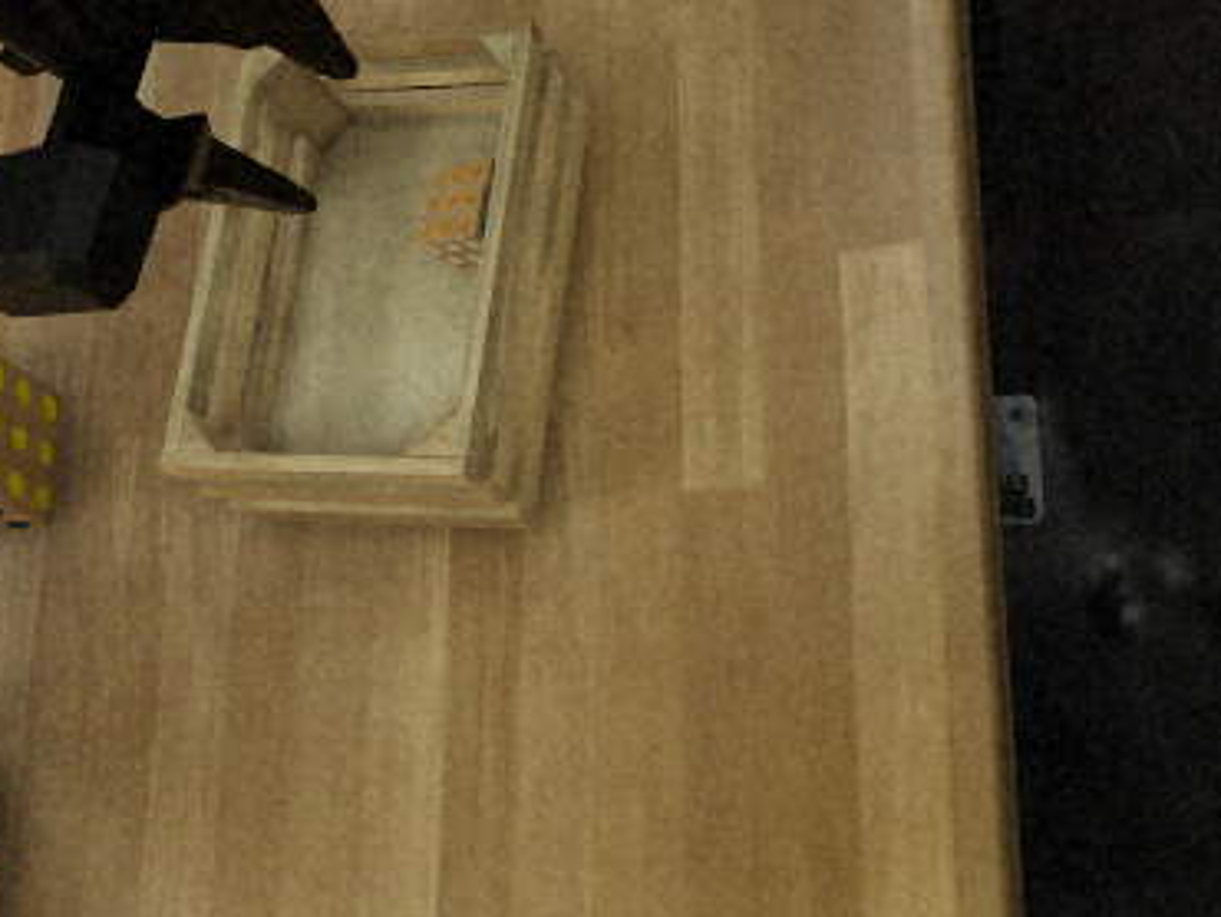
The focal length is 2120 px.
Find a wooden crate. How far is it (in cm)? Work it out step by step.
Pixel: (430, 354)
Edge pixels: (342, 520), (410, 26)
Apparent span = √((410 − 342)² + (520 − 26)²) = 499 px
Physical span ≈ 17.0 cm
Depth = focal length × physical span / apparent span = 2120 × 17.0 / 499 = 72.2 cm
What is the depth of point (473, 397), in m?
0.661
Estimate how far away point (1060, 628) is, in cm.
133.6
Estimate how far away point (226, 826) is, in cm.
70.9
